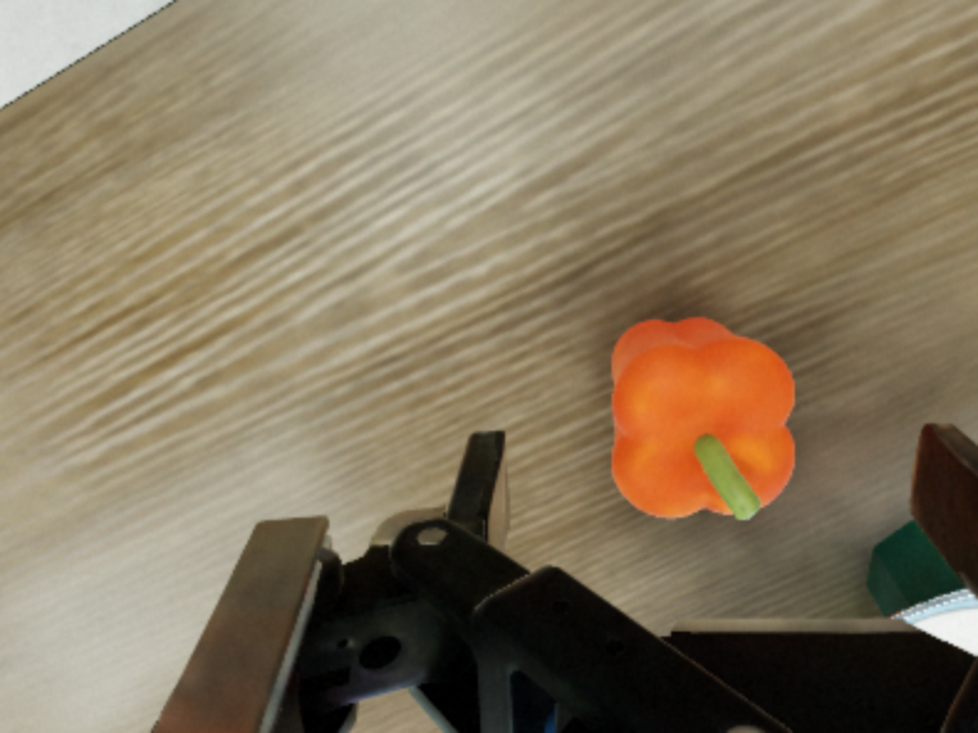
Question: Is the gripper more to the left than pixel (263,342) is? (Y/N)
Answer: N

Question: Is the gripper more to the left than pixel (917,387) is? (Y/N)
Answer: Y

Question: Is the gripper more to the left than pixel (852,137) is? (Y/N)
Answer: Y

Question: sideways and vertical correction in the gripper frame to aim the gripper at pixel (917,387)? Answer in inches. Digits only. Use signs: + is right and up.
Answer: (3.0, -0.4)

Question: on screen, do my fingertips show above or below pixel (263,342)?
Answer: below

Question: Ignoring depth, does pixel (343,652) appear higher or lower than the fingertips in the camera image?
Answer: lower

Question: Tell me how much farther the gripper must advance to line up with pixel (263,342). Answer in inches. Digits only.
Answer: 2.4

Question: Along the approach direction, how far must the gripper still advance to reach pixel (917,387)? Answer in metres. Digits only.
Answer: 0.059

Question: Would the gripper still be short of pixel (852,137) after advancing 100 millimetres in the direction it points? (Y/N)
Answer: N

